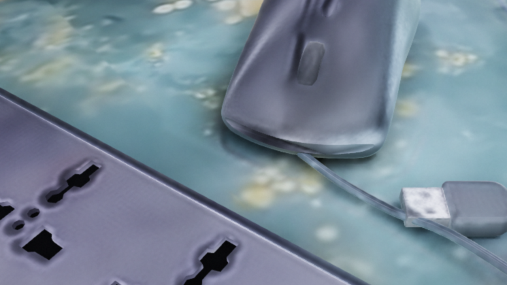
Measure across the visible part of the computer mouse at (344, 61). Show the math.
Physical size ≈ 5.4 cm
Opposite edges: (248, 35), (400, 77)
Size in the image = √((400 − 248)² + (77 − 35)²) = 158 px
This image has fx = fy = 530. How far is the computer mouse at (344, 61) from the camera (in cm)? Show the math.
Distance = focal length × physical size / size in the image = 530 × 5.4 / 158 = 18.1 cm
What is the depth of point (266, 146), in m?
0.175
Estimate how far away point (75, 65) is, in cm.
21.6
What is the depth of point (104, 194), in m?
0.133
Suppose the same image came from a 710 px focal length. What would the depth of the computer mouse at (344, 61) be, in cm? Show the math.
Distance = focal length × physical size / size in the image = 710 × 5.4 / 158 = 24.3 cm
